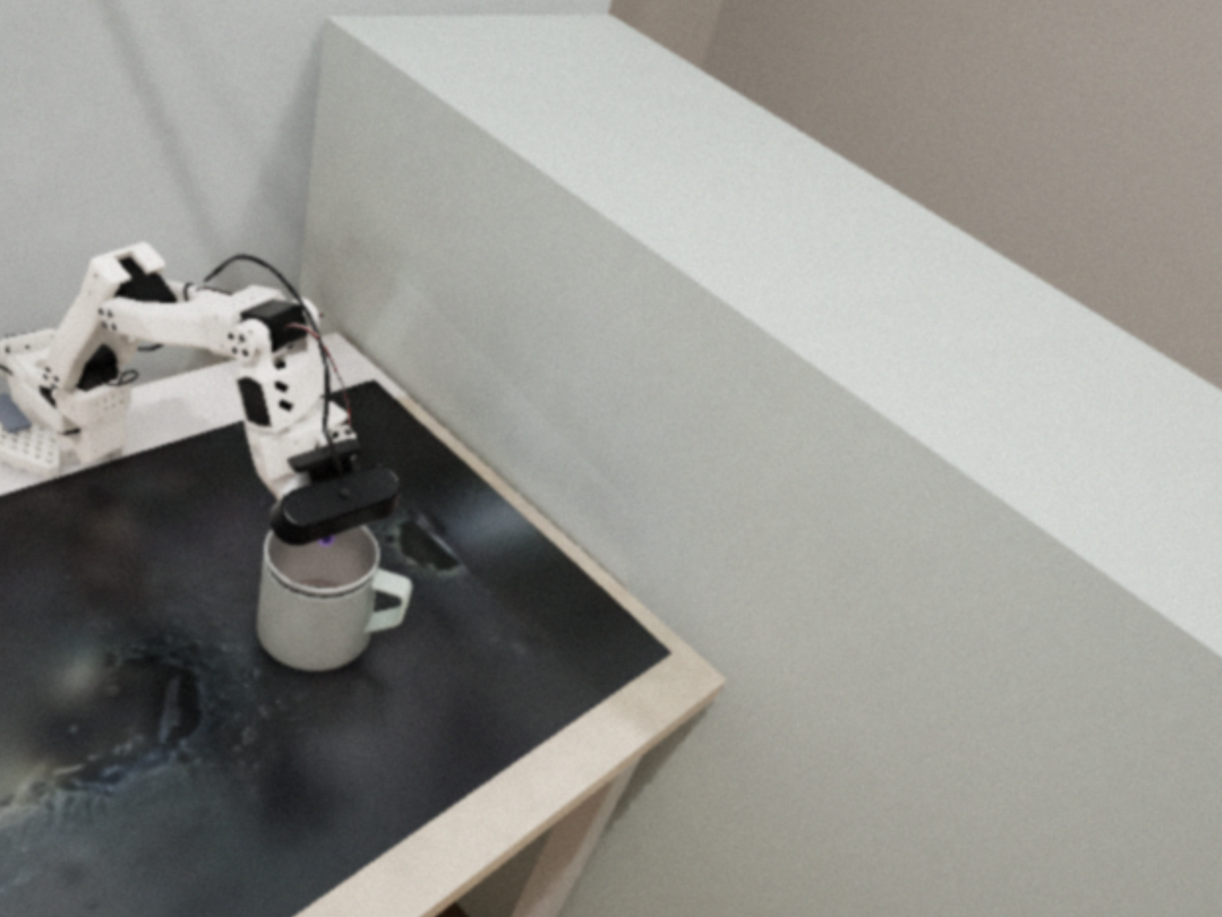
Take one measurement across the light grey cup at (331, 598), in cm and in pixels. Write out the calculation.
Actual size ≈ 11.5 cm
Edge pixels: (259, 598), (408, 598)
Size in pixels = 408 − 259 = 149 px
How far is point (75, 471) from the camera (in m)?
0.889
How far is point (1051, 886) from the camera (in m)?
0.768
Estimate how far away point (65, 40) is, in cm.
82.7
